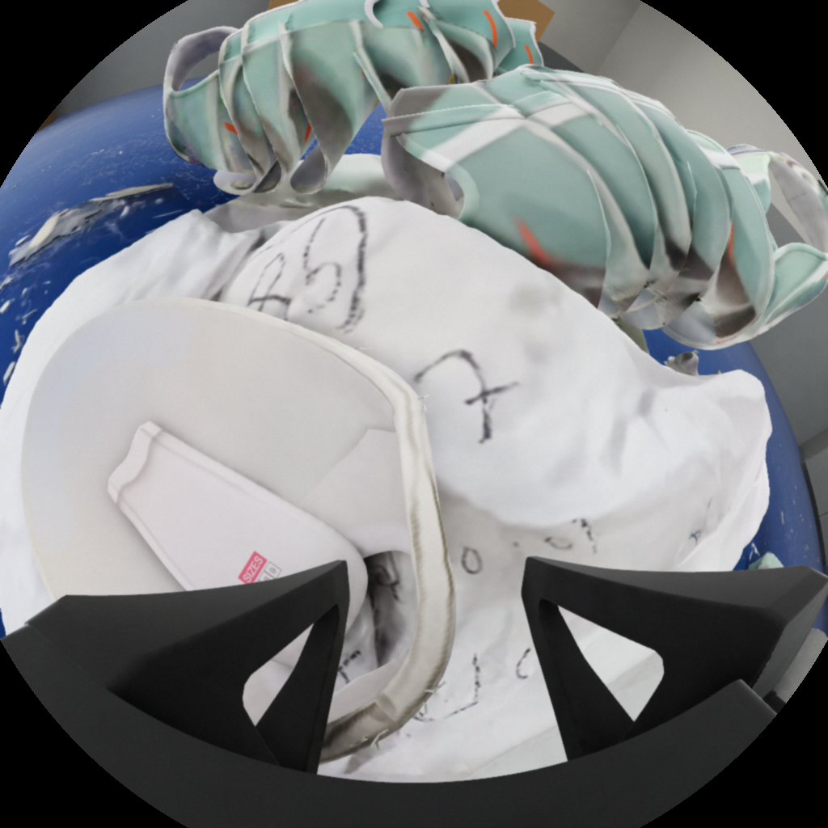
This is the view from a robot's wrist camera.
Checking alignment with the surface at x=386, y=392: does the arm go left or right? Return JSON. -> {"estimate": "left"}
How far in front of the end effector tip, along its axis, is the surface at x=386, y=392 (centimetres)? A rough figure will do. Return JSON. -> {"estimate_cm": 4}
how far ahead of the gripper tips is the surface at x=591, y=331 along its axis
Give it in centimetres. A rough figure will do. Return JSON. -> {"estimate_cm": 6}
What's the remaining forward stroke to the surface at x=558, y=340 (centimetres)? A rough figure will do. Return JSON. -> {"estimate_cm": 5}
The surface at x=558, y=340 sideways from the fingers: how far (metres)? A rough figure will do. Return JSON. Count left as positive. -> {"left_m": -0.06}
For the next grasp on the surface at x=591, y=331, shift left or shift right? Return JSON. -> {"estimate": "right"}
